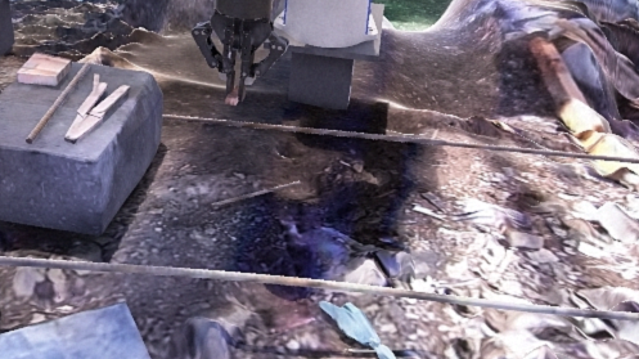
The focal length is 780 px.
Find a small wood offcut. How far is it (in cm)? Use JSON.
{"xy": [52, 68], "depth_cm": 111.3}
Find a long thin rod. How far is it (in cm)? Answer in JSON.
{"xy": [568, 310], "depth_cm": 89.2}
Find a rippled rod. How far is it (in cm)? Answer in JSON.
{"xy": [43, 125], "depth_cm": 99.4}
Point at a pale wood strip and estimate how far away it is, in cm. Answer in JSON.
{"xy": [82, 120], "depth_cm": 101.8}
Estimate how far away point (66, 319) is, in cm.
79.2
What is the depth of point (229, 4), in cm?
99.2
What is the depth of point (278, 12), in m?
1.464
